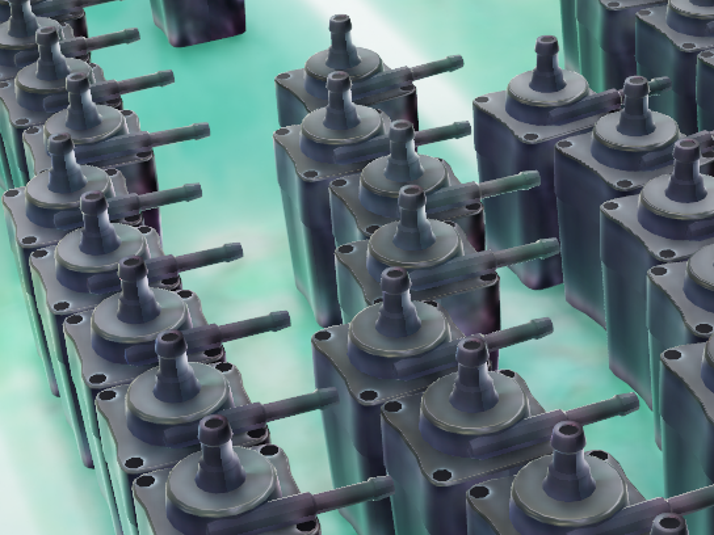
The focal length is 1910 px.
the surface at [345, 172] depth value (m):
0.65
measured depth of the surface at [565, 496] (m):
0.48
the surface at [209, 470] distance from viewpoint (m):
0.49
